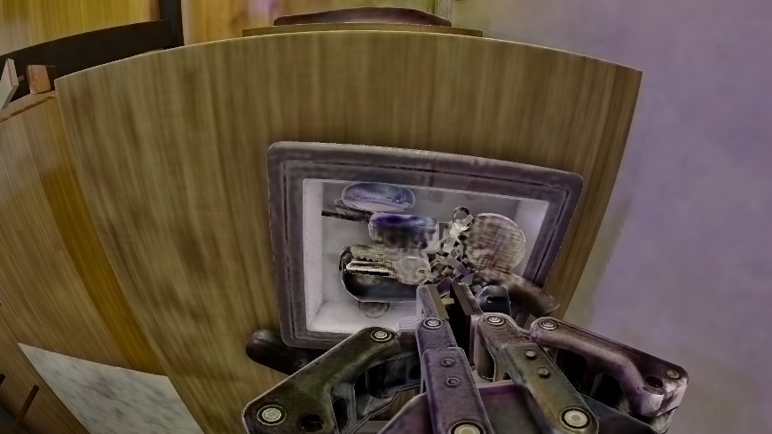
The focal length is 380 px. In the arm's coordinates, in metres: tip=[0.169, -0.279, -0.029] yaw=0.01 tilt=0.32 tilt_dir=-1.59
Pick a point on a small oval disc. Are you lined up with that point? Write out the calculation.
Small oval disc: pixel (401, 200)
Going straight down, the gripper lands at: (426, 236)
Error right in the picture ≈ -0.018 m
Error up in the picture ≈ 0.036 m
Picture right, in the arm's axes = (cos(yaw), sin(yaw)) = (cos(0.01), sin(0.01)) = (1.000, 0.010)
Picture up, in the arm's axes = (-sin(yaw), cos(yaw)) = (-0.010, 1.000)
Move = error right × picture right + error up × picture up = -0.018 × (1.000, 0.010) + 0.036 × (-0.010, 1.000) = (-0.018, 0.036) m
Target = tip + move = (0.169, -0.279) + (-0.018, 0.036) = (0.151, -0.243) m
Length of the move = √((-0.018)² + 0.036²) = 0.040 m
Lined up (within 0.02 m)? 0.040 ≥ 0.02, so no
